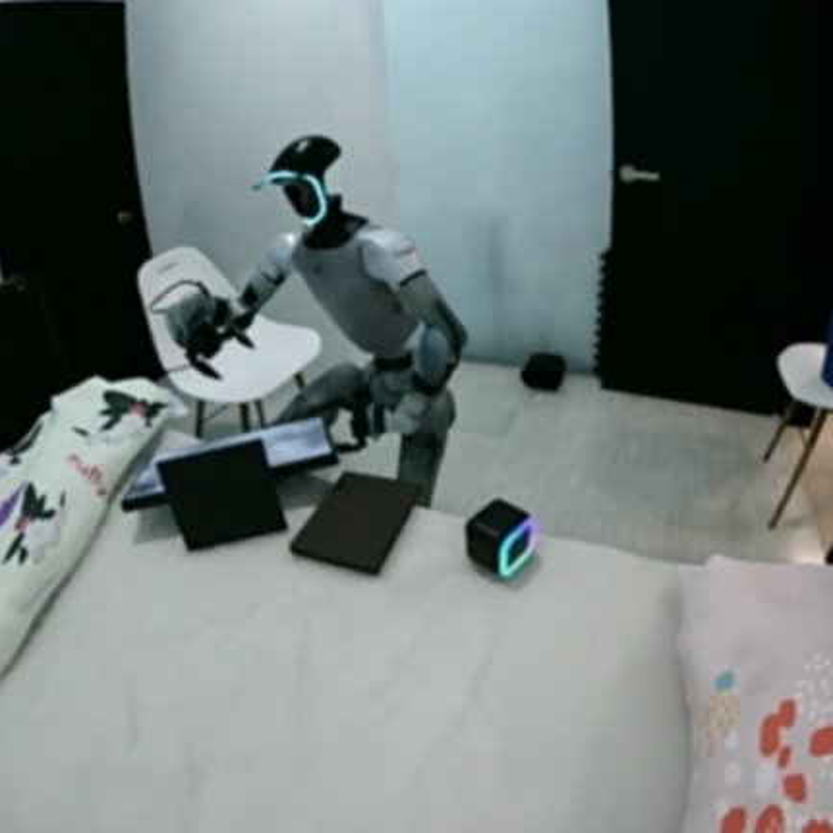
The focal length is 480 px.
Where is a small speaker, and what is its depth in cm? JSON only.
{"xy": [509, 536], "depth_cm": 60.2}
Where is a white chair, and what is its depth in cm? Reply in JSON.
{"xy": [826, 399], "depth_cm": 98.5}
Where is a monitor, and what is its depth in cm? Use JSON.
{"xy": [244, 495], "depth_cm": 68.0}
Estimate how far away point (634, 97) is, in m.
1.42
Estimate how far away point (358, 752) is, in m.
0.40
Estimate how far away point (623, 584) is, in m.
0.60
